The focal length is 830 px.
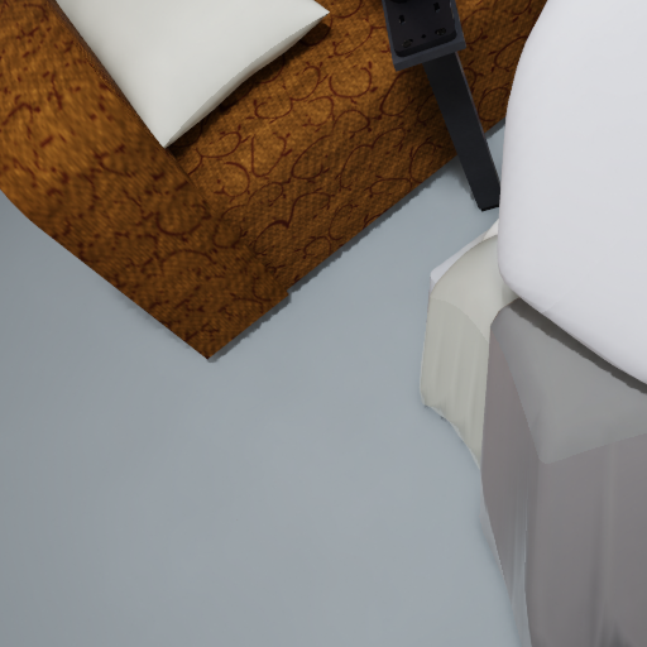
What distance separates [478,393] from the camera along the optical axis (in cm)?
108.1

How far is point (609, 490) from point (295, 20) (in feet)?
2.347

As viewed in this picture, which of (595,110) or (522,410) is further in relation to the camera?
(522,410)

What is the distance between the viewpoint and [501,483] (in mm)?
1029

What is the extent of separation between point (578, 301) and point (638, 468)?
217mm

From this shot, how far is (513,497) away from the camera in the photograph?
1.003m

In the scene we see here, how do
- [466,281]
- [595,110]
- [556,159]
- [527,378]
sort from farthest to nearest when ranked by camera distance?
[466,281], [527,378], [556,159], [595,110]

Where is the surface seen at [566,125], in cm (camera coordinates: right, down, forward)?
(21.4, -17.4, 72.3)

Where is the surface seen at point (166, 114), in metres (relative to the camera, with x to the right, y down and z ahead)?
(-0.212, -0.282, 1.109)

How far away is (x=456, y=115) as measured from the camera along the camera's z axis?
1110 millimetres

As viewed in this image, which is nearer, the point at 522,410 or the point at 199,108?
the point at 522,410

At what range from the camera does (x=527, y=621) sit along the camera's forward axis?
39.51 inches

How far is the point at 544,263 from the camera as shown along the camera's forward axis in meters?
0.819

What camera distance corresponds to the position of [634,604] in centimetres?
95.0

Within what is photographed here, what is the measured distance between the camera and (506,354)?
0.981 m

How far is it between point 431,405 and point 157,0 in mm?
691

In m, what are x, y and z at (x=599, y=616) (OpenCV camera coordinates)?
(0.317, 0.336, 0.965)

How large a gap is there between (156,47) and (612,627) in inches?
36.58

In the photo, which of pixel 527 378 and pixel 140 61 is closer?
pixel 527 378

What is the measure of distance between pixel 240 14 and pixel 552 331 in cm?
58.6

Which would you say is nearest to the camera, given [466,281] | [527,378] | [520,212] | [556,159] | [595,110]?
[595,110]

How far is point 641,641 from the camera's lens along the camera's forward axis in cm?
96.2

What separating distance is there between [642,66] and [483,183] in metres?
0.591
